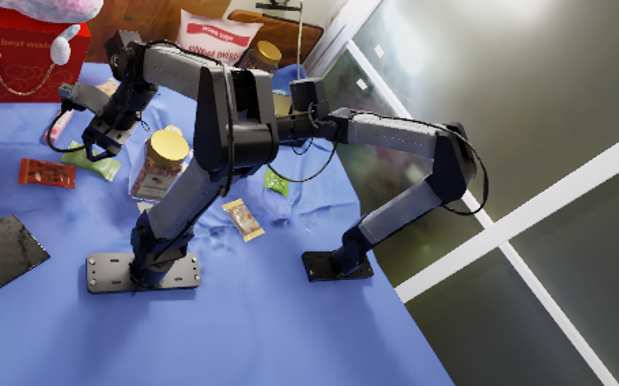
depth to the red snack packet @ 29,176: 31.0in
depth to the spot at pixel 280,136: 37.9in
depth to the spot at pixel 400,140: 33.5in
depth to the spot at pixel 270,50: 47.9in
